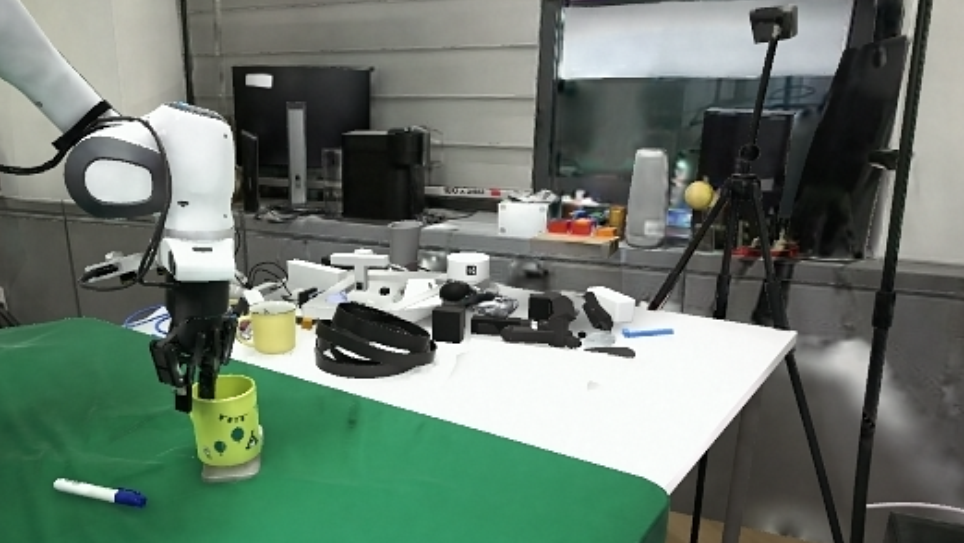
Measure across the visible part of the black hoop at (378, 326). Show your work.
Actual size ≈ 18.2 cm
Opposite edges: (335, 312), (428, 343)
Size in the image = sqrt((428 - 335)^2 + (343 - 312)^2) = 98 px
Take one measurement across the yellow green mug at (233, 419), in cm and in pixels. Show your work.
Actual size ≈ 8.2 cm
Opposite edges: (193, 423), (258, 417)
Size in the image = sqrt((258 - 193)^2 + (423 - 417)^2) = 65 px
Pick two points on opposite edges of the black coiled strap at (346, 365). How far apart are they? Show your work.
Actual size ≈ 15.4 cm
Opposite edges: (314, 359), (393, 375)
Size in the image = sqrt((393 - 314)^2 + (375 - 359)^2) = 81 px
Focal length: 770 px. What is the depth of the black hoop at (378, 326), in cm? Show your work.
Depth = focal length * actual size / size in the image = 770 * 18.2 / 98 = 143.0 cm
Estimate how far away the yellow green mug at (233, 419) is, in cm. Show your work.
Depth = focal length * actual size / size in the image = 770 * 8.2 / 65 = 97.1 cm
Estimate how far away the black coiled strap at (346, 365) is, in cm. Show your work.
Depth = focal length * actual size / size in the image = 770 * 15.4 / 81 = 146.4 cm
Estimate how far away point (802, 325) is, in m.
1.969
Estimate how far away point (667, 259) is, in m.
2.077
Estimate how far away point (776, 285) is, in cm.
160.7
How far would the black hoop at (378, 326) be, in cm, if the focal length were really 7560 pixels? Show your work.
Depth = focal length * actual size / size in the image = 7560 * 18.2 / 98 = 1404.0 cm
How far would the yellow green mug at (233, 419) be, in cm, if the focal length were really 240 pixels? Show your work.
Depth = focal length * actual size / size in the image = 240 * 8.2 / 65 = 30.3 cm
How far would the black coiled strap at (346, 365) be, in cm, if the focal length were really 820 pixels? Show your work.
Depth = focal length * actual size / size in the image = 820 * 15.4 / 81 = 155.9 cm
